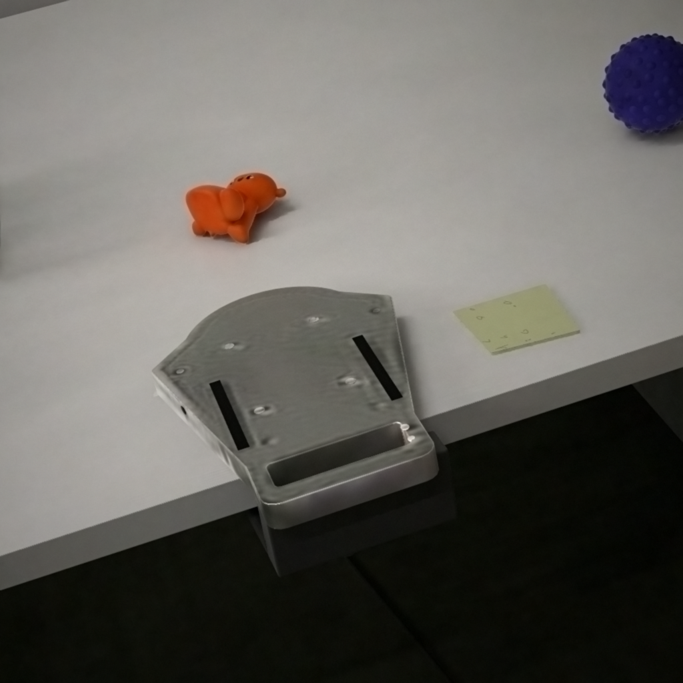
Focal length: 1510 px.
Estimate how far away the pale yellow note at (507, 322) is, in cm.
115.7
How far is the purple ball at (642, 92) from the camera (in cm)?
134.1
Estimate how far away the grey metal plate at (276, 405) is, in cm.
105.1
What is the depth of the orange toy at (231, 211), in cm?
136.8
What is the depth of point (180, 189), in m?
1.458
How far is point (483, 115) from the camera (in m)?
1.475
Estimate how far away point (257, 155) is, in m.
1.495
